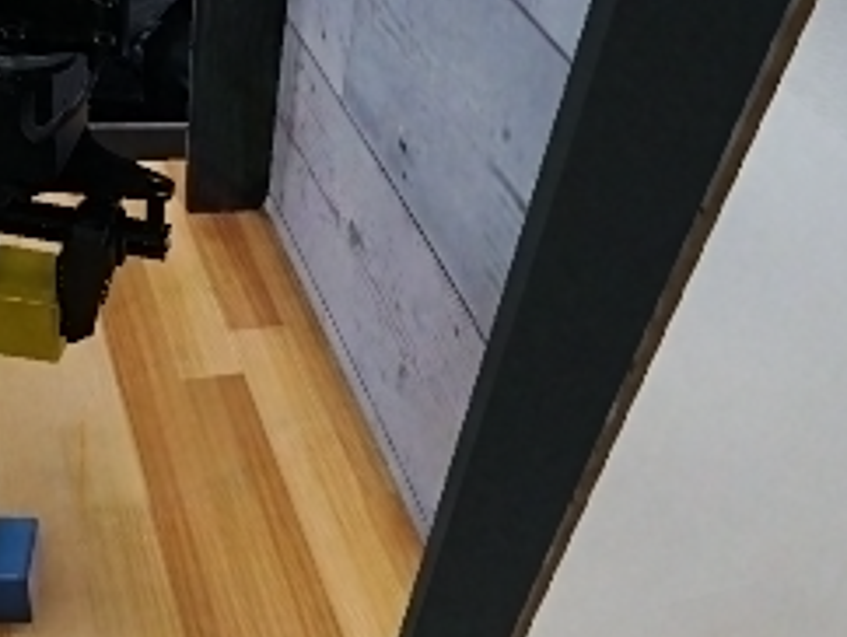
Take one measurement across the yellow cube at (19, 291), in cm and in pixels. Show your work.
Actual size ≈ 4.1 cm
Endpoints: (19, 245), (19, 357)
Size in pixels = 357 − 245 = 112 px
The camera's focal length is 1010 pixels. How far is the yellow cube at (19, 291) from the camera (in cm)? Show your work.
Distance from the camera = focal length × actual size / size in pixels = 1010 × 4.1 / 112 = 37.0 cm
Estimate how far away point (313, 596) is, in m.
0.419
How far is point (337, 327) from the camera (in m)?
0.520
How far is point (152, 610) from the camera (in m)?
0.400
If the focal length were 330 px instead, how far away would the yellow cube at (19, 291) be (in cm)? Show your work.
Distance from the camera = focal length × actual size / size in pixels = 330 × 4.1 / 112 = 12.1 cm
